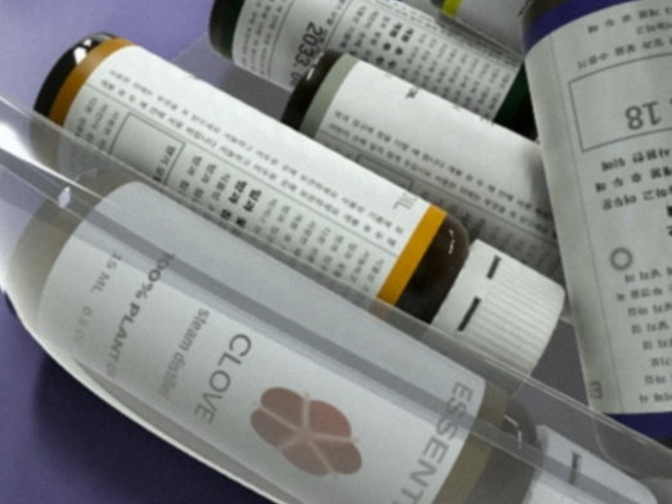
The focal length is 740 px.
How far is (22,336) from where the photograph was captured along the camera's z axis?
10.1 centimetres

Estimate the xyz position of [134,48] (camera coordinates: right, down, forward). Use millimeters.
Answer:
(-30, -30, 109)

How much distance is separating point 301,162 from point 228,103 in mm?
15

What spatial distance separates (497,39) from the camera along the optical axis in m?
0.138

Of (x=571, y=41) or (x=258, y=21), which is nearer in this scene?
(x=571, y=41)

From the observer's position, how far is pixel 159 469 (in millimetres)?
94

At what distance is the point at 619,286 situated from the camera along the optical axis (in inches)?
3.66

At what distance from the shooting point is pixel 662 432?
0.293ft

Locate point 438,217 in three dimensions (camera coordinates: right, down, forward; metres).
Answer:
(0.014, -0.005, 0.102)

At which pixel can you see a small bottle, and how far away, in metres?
(650, 306), 0.091 metres

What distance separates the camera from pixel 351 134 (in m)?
0.116

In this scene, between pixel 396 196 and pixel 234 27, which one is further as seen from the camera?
pixel 234 27

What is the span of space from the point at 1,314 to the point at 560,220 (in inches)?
3.09

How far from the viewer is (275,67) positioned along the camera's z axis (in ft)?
0.461

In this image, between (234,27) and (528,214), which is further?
(234,27)

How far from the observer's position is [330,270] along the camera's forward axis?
98mm

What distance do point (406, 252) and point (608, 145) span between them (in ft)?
0.091
